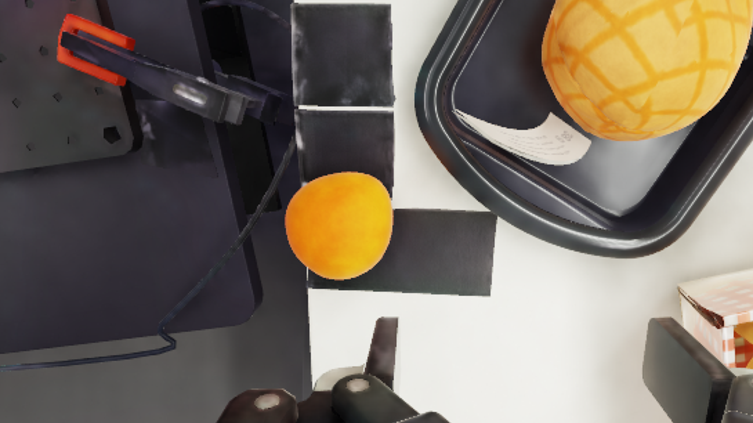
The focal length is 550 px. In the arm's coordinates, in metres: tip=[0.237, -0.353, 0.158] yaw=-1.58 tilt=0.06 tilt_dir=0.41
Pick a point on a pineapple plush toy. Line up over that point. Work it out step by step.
Pineapple plush toy: at (661, 31)
Spot straight below the gripper: (481, 233)
Error right in the image ≈ 0.054 m
Error up in the image ≈ 0.094 m
Image right, in the arm's axes = (cos(yaw), sin(yaw)) = (cos(-1.58), sin(-1.58)) = (-0.009, -1.000)
Image up, in the arm's axes = (-sin(yaw), cos(yaw)) = (1.000, -0.009)
Move = error right × image right + error up × image up = 0.054 × (-0.009, -1.000) + 0.094 × (1.000, -0.009) = (0.094, -0.055) m
Target = tip + move = (0.237, -0.353) + (0.094, -0.055) = (0.331, -0.408) m
Distance to move = √(0.094² + (-0.055)²) = 0.109 m
Already lined up (within 0.02 m)? 0.109 ≥ 0.02, so no
